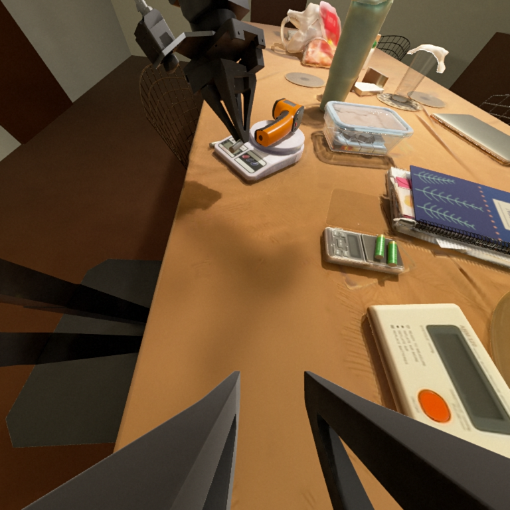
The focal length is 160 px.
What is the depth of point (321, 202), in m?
0.31
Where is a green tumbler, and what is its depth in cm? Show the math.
Pixel: (353, 58)
Edges: (336, 45), (366, 59)
Size in pixels = √((366 − 336)² + (59 − 45)²) = 33 px
Actual size ≈ 8.9 cm
Depth = focal length × actual size / size in pixels = 160 × 8.9 / 33 = 43.2 cm
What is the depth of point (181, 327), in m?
0.19
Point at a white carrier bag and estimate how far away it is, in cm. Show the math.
Pixel: (311, 18)
Edges: (280, 30), (320, 25)
Size in pixels = √((320 − 280)² + (30 − 25)²) = 40 px
Actual size ≈ 20.3 cm
Depth = focal length × actual size / size in pixels = 160 × 20.3 / 40 = 81.2 cm
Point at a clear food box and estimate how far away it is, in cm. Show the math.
Pixel: (375, 148)
Edges: (324, 135), (391, 150)
Size in pixels = √((391 − 324)² + (150 − 135)²) = 69 px
Actual size ≈ 17.2 cm
Depth = focal length × actual size / size in pixels = 160 × 17.2 / 69 = 39.9 cm
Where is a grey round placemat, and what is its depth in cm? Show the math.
Pixel: (303, 80)
Edges: (284, 76), (325, 83)
Size in pixels = √((325 − 284)² + (83 − 76)²) = 42 px
Actual size ≈ 17.7 cm
Depth = focal length × actual size / size in pixels = 160 × 17.7 / 42 = 67.4 cm
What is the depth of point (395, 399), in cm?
16.2
